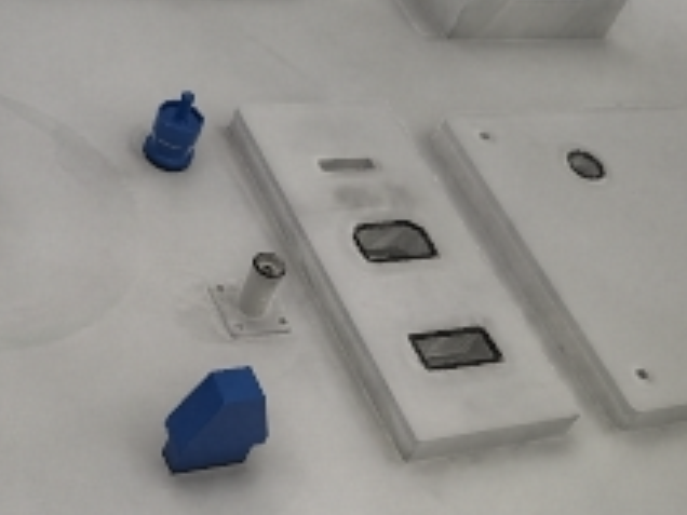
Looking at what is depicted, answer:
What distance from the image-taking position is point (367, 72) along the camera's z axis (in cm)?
45.4

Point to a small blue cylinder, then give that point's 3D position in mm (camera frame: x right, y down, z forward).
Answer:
[173,118], at (-44, -36, 385)

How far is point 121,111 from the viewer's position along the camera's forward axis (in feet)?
1.317

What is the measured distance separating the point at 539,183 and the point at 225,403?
0.157 m

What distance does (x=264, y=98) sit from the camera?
0.427 meters

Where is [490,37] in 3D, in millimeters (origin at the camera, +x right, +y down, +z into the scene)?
(48, -72, 491)

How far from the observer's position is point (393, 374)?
356 mm

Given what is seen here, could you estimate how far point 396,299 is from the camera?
0.375 meters

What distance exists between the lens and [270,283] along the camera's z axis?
1.161 feet

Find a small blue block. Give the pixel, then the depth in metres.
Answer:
(218,419), 0.310 metres

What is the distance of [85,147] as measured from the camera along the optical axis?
1.267ft

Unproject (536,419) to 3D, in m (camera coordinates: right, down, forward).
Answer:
(0.047, 0.040, 0.362)

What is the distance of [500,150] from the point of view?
17.13 inches

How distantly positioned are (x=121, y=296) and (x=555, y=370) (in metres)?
0.117

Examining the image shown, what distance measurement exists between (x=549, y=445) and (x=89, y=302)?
0.120 meters
